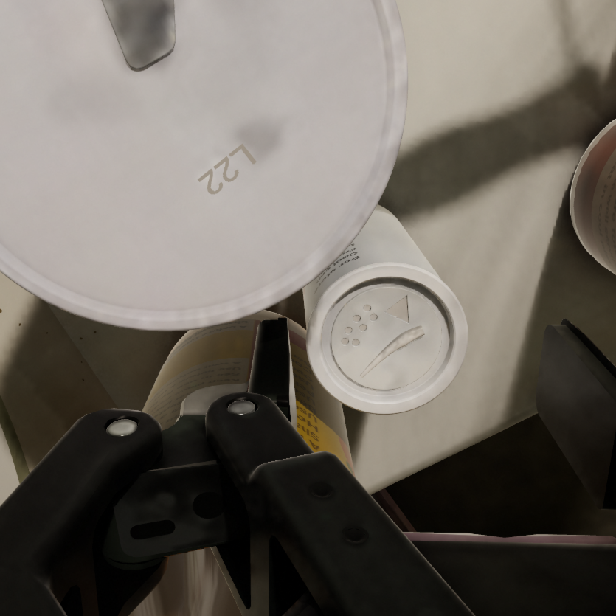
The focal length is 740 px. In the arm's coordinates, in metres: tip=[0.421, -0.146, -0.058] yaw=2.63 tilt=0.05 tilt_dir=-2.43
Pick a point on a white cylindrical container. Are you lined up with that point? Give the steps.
White cylindrical container: at (401, 324)
Where the gripper would land: (401, 322)
Gap right in the image ≈ 0.000 m
Gap up in the image ≈ 0.000 m
Image right, in the arm's axes = (cos(yaw), sin(yaw)) = (cos(2.63), sin(2.63)) = (-0.872, 0.490)
Image up, in the arm's axes = (-sin(yaw), cos(yaw)) = (-0.490, -0.872)
Move = gap right × image right + gap up × image up = 0.000 × (-0.872, 0.490) + 0.000 × (-0.490, -0.872) = (0.000, 0.000) m
New position = tip + move = (0.421, -0.146) + (0.000, 0.000) = (0.421, -0.146) m
Distance to move = √(0.000² + 0.000²) = 0.000 m
Lined up (within 0.02 m)? 0.000 < 0.02, so yes
